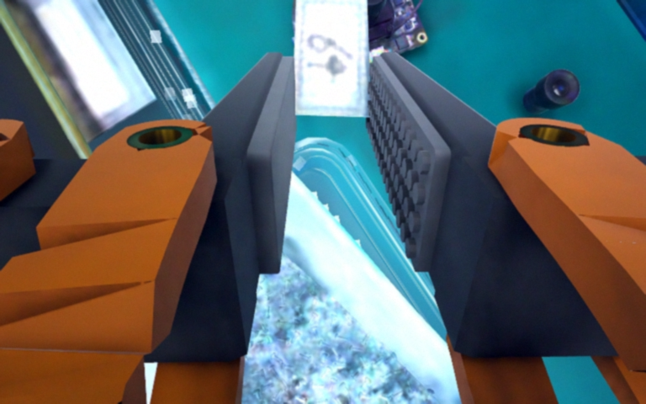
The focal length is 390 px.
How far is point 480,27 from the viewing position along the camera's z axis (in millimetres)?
174

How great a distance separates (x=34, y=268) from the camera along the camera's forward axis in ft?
0.069

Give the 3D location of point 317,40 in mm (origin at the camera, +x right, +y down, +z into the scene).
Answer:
(-2, -45, 108)

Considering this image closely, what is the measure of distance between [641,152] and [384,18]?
12.9 centimetres

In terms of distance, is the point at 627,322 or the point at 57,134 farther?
the point at 57,134

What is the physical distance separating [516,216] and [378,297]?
4.90 inches

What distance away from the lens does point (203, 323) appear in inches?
1.70

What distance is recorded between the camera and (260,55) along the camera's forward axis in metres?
0.171

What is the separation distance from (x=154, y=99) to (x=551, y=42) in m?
0.173

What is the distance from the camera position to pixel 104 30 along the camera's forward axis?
0.154 metres

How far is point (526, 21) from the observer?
0.175 m

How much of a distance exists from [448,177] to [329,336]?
0.121 meters

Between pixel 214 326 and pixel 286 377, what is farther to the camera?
pixel 286 377

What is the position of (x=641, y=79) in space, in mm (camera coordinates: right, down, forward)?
(143, -55, 174)

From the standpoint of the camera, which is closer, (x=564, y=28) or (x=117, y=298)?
(x=117, y=298)

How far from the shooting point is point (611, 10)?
176 millimetres

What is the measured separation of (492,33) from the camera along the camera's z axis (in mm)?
174
